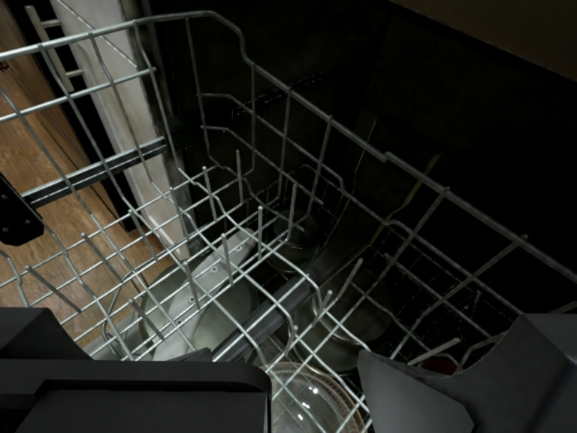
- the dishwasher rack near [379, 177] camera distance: 287 mm.
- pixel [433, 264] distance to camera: 923 mm.
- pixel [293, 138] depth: 671 mm.
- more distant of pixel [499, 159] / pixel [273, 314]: Pixel [499, 159].
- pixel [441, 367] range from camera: 480 mm.
